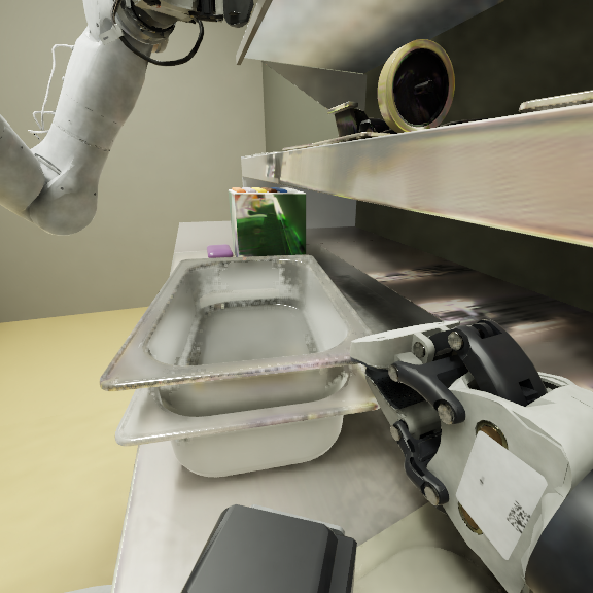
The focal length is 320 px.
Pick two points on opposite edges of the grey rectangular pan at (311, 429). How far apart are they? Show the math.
True size ≈ 14.9 cm
Edge pixels: (115, 440), (366, 411)
Apparent size = √((366 - 115)² + (440 - 411)²) = 253 px
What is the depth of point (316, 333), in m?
0.35
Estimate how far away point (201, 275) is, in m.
0.39
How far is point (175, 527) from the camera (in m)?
0.20
